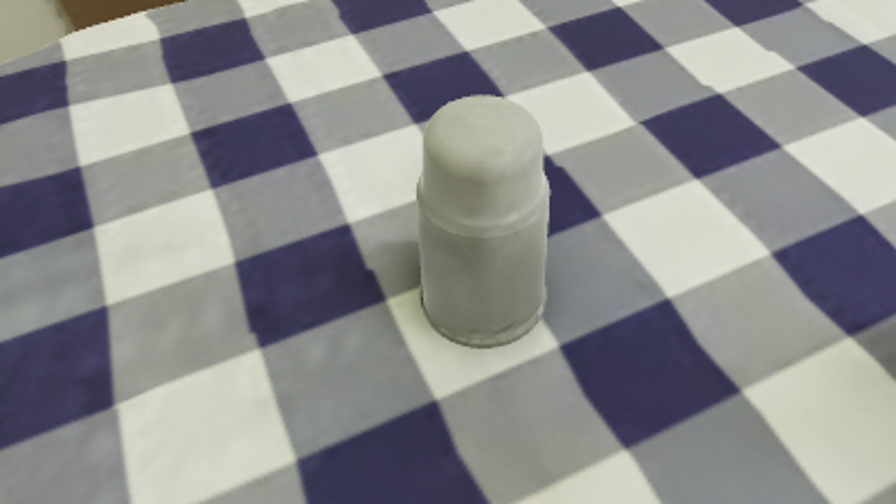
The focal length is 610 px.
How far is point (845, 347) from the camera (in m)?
0.19
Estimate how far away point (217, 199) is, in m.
0.24
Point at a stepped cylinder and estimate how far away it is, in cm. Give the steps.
Pixel: (487, 208)
Edges: (419, 221), (546, 221)
Size in pixels = 546 - 419 = 127 px
Physical size ≈ 3.4 cm
Depth = focal length × physical size / size in pixels = 610 × 3.4 / 127 = 16.3 cm
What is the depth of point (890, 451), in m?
0.17
